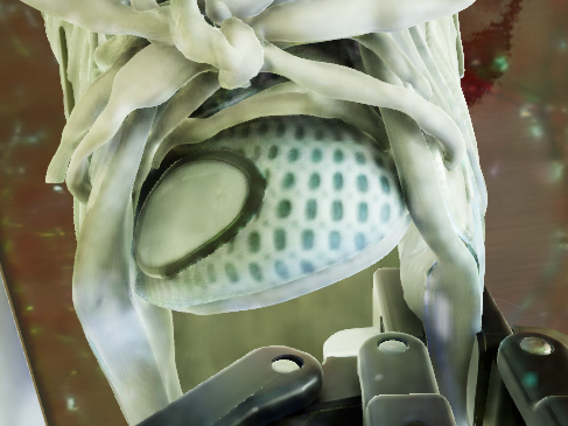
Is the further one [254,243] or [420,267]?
[420,267]

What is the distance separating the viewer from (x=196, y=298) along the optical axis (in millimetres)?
109

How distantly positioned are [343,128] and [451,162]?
0.017 meters

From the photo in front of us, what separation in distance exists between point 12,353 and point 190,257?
13.84 inches

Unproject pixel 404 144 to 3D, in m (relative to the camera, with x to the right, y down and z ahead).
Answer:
(0.017, -0.010, 0.103)

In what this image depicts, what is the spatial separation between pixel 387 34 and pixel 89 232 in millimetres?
53

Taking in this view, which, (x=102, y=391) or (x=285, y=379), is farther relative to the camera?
(x=102, y=391)

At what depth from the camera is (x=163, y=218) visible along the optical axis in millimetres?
119

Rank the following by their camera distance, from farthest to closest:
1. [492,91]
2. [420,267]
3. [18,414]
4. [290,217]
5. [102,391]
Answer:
[18,414]
[102,391]
[492,91]
[420,267]
[290,217]

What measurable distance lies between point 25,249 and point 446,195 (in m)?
0.275

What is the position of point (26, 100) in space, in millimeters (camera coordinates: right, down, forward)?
(-113, -49, 318)

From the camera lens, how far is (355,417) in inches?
4.64

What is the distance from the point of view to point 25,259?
13.38 inches

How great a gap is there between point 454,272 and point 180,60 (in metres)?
0.055

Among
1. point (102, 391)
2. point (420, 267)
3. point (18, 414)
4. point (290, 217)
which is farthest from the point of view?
point (18, 414)

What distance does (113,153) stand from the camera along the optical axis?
108 millimetres

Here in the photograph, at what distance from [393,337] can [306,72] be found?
52 millimetres

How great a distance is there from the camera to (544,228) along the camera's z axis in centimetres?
32.6

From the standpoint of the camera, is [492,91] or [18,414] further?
[18,414]

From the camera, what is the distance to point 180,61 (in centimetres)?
10.0

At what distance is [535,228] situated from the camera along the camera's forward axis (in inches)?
12.84

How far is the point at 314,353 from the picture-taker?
19.4 cm

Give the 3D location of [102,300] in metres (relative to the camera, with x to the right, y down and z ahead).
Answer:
(-0.031, 0.015, 0.121)
